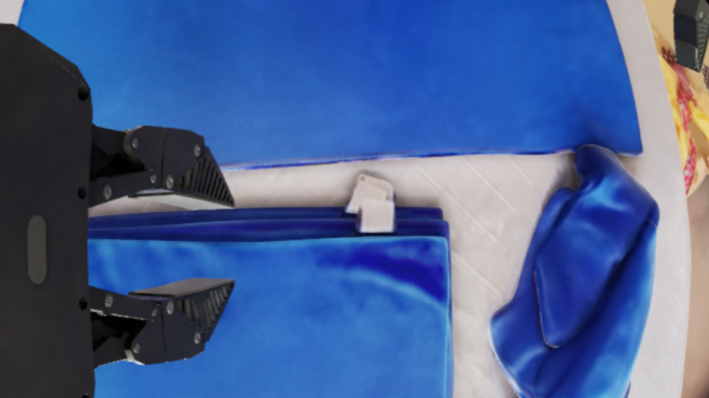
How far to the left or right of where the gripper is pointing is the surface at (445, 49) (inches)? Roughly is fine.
Maybe 6 inches to the right.
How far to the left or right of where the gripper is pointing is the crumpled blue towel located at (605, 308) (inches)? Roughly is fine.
Maybe 12 inches to the right.
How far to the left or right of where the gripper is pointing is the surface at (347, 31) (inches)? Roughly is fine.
Maybe 3 inches to the right.
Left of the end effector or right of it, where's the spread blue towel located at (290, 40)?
right
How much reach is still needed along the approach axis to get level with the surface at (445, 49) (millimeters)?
Something like 111 millimeters.
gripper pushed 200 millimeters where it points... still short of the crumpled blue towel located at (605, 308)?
no
